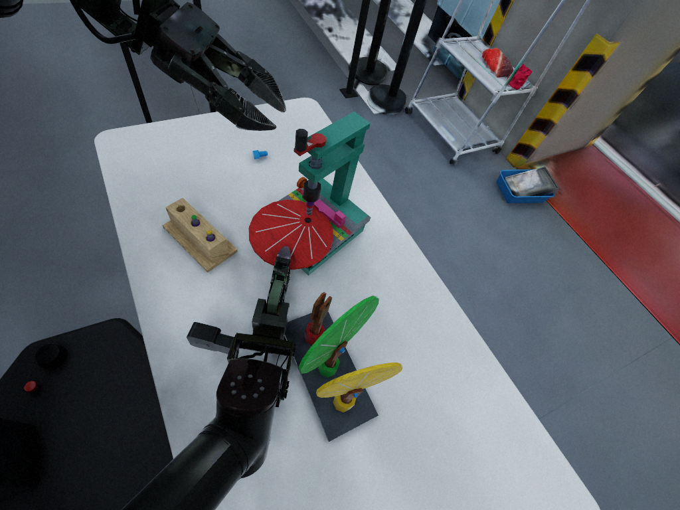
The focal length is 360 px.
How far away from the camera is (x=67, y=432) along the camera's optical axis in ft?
3.036

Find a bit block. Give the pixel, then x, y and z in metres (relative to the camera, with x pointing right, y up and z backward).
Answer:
(197, 243), at (-0.286, 0.023, -0.720)

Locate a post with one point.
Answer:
(418, 4)

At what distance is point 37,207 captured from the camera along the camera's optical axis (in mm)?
1618

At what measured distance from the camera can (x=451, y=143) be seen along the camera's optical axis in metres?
2.238

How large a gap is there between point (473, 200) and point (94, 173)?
6.658 ft

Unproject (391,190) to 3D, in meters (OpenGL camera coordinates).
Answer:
(0.294, 0.369, -2.046)

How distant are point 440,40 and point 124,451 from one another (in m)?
2.405

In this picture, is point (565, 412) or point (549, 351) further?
point (549, 351)

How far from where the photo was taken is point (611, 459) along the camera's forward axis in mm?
1436

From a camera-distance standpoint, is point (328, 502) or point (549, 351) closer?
point (328, 502)

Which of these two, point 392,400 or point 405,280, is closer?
point 392,400

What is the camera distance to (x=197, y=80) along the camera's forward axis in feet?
1.476

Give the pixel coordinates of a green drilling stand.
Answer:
(330,143)

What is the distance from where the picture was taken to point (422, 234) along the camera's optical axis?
6.258ft

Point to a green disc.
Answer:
(347, 327)

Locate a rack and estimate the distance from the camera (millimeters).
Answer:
(467,54), 2078 millimeters

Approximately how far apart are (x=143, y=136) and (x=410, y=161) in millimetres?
1623

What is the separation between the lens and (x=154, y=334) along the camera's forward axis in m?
0.649

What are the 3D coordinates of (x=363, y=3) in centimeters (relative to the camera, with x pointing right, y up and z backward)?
(13.2, 140.6, -200.6)

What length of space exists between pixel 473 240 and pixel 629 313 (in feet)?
2.826

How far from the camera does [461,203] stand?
208.1cm

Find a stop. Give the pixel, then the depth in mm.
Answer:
[337, 222], 762 mm
